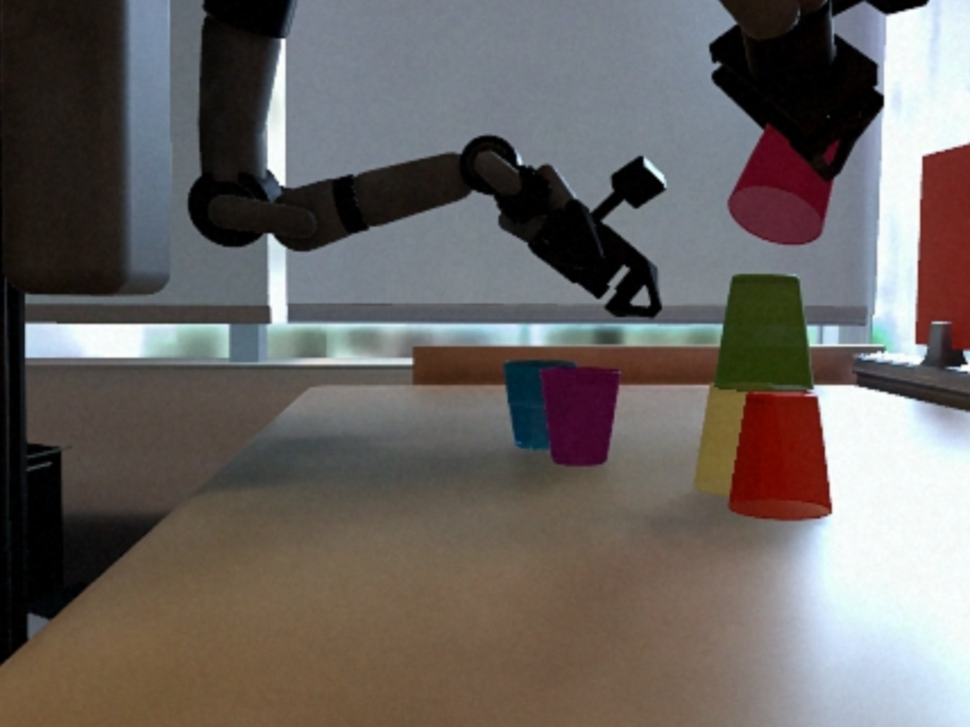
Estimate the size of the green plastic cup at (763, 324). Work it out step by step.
Physical size ~ 8.8 cm
Edges: (763, 274), (763, 391)
Size in pixels = 391 - 274 = 117 px
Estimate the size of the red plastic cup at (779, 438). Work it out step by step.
Physical size ~ 9.1 cm
Edges: (779, 392), (779, 520)
Size in pixels = 520 - 392 = 128 px
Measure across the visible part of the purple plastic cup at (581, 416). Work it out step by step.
Physical size ~ 6.2 cm
Edges: (546, 416), (614, 416)
Size in pixels = 614 - 546 = 68 px
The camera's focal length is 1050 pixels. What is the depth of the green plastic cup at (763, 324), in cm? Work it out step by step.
Depth = focal length * physical size / size in pixels = 1050 * 8.8 / 117 = 79.0 cm
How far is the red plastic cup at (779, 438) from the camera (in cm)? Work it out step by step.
Depth = focal length * physical size / size in pixels = 1050 * 9.1 / 128 = 74.6 cm
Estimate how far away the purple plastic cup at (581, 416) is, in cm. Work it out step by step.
Depth = focal length * physical size / size in pixels = 1050 * 6.2 / 68 = 95.7 cm
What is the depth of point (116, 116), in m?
0.81
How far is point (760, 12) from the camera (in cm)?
63.0
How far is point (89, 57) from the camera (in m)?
0.79
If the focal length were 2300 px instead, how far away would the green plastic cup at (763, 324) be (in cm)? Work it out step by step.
Depth = focal length * physical size / size in pixels = 2300 * 8.8 / 117 = 173.0 cm
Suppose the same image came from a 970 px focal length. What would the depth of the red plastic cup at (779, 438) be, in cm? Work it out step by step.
Depth = focal length * physical size / size in pixels = 970 * 9.1 / 128 = 69.0 cm
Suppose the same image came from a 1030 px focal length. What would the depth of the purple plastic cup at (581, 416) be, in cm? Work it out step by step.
Depth = focal length * physical size / size in pixels = 1030 * 6.2 / 68 = 93.9 cm
